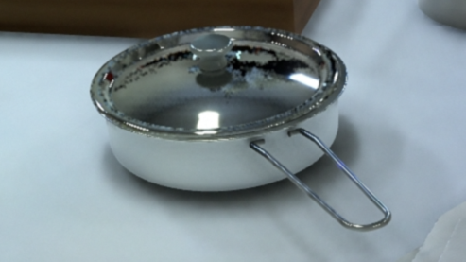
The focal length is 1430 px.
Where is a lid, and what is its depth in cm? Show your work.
Pixel: (173, 78)
Endpoints: (89, 93), (341, 70)
Apparent size = √((341 − 89)² + (93 − 70)²) = 253 px
Actual size ≈ 9.7 cm
Distance = focal length × actual size / apparent size = 1430 × 9.7 / 253 = 54.8 cm
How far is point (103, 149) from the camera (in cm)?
57.4
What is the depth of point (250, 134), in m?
0.513
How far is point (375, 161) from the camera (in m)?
0.540
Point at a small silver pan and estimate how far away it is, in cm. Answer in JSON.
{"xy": [150, 150], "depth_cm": 53.0}
